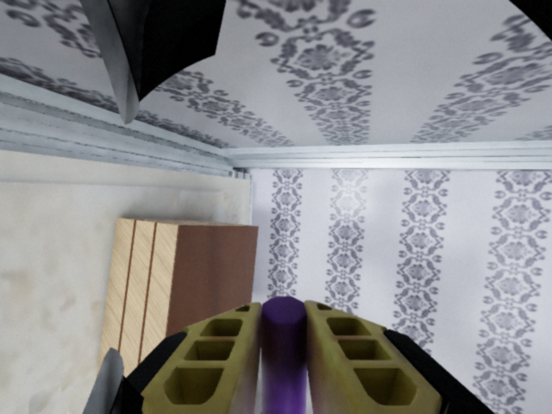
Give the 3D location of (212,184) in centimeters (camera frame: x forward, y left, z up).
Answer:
(38.5, 10.7, 3.8)

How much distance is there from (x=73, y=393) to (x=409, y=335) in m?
0.505

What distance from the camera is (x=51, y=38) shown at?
0.506 feet

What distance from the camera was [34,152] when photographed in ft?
0.611

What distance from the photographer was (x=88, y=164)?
213 millimetres

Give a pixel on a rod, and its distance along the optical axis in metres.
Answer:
(280, 393), 0.086 metres

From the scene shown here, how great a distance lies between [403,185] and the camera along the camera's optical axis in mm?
430

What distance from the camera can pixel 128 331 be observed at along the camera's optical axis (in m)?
0.221

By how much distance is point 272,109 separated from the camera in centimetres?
26.4

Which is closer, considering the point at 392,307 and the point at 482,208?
the point at 482,208

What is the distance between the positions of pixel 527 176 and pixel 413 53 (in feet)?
1.252

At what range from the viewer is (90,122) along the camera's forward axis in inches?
10.71

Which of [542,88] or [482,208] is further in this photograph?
[482,208]

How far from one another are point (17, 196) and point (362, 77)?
0.280 meters

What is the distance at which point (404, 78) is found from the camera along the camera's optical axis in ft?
0.599

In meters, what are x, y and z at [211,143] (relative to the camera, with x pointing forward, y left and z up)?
(0.481, 0.135, 0.133)

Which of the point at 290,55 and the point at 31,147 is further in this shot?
the point at 31,147

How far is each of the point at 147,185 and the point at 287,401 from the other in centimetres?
26.2
